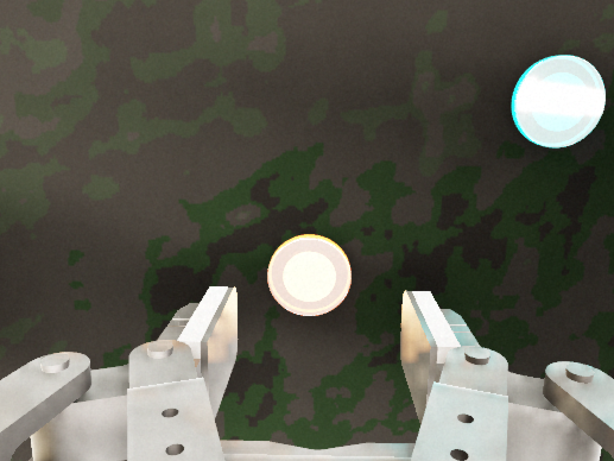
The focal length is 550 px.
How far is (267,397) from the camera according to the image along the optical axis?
0.210 m

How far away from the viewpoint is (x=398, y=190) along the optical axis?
7.40 inches

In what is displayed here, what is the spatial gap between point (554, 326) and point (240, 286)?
0.116 m

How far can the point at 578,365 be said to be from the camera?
0.105 m

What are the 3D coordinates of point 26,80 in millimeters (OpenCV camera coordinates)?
(-91, -49, 182)

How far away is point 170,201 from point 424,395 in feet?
0.363

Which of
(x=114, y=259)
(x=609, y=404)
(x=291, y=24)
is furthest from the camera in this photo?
(x=114, y=259)

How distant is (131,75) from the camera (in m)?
0.181

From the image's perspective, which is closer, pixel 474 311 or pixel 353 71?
pixel 353 71

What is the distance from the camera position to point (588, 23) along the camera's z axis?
0.172 metres

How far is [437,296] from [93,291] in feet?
0.407

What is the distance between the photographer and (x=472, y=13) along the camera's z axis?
0.173 meters

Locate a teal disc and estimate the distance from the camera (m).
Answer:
[545,90], 0.172 m

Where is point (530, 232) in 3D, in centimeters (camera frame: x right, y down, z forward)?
(7.8, 0.1, 19.0)

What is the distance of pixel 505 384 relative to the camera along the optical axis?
101mm

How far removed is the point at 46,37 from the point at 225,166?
0.226 feet

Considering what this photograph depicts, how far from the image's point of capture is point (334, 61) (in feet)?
0.583

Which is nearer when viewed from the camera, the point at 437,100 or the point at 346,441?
the point at 437,100
